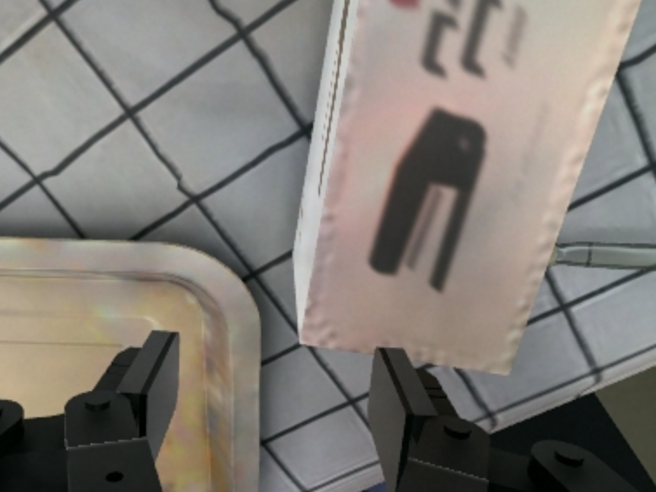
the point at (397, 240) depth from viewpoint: 162mm
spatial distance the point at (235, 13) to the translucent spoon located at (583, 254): 146mm
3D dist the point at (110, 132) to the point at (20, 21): 45mm
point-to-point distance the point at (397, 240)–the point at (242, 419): 123mm
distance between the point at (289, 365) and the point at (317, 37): 134mm
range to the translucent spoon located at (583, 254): 222mm
